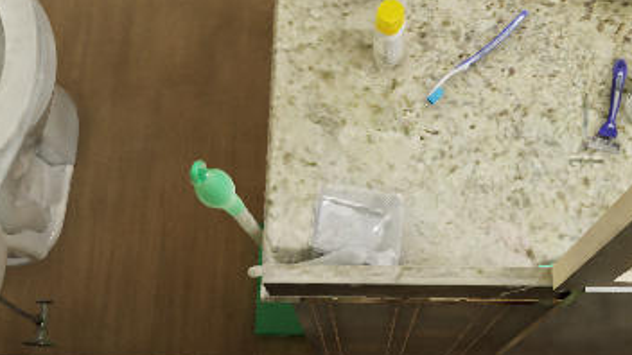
**Question:** Can you tell how far the dark blue razor at (616, 92) is from the camera (mm)?
**Answer:** About 1025 millimetres from the camera.

**Question:** The flat plastic packet at (356, 226) further away than the spot at (27, 124)?
**Answer:** no

**Question:** camera distance: the spot at (105, 17) less than the spot at (219, 348)?
**Answer:** no

**Question:** The spot at (203, 2) and the spot at (412, 137): which one is nearer to the camera?
**Answer:** The nearer one is the spot at (412, 137).

**Question:** More than 600 millimetres between the camera and the spot at (302, 43)?
**Answer:** yes

